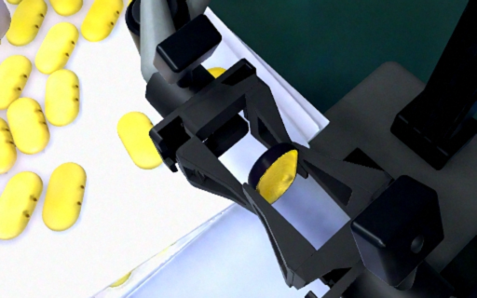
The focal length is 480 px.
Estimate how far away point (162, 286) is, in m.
0.532
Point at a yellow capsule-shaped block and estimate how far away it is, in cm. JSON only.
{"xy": [66, 214], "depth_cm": 53.5}
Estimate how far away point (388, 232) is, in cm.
22.7
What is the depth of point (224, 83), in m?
0.394
